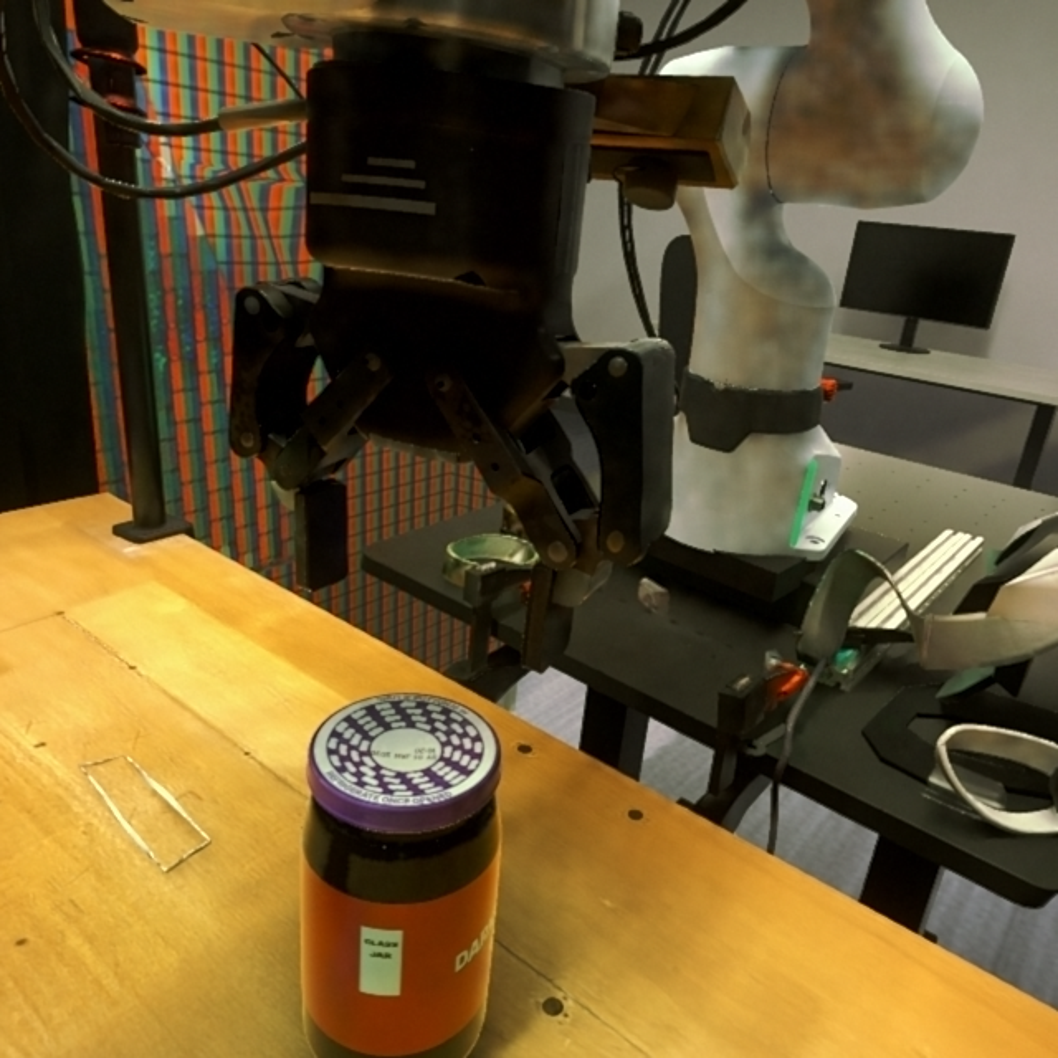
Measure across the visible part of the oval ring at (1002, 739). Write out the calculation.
Actual size ~ 5.6 cm
Edges: (996, 729), (996, 826)
Size in the image = 826 - 729 = 97 px
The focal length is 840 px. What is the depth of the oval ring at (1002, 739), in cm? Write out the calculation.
Depth = focal length * actual size / size in the image = 840 * 5.6 / 97 = 48.5 cm
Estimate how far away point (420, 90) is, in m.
0.20
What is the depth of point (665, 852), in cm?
44.0
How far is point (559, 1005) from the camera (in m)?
0.35
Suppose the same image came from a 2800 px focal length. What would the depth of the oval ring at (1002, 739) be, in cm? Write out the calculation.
Depth = focal length * actual size / size in the image = 2800 * 5.6 / 97 = 161.6 cm
